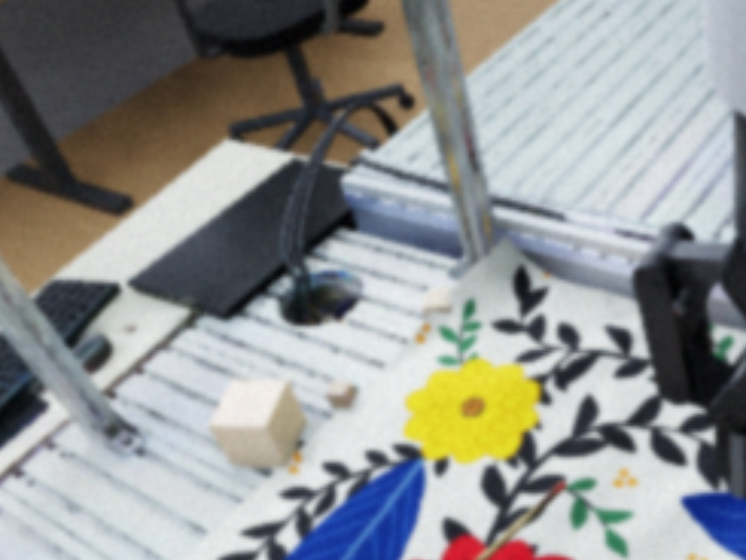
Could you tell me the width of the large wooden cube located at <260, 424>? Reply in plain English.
About 9.3 centimetres, judging by the image.
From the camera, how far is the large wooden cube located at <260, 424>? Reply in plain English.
Roughly 77.9 centimetres.
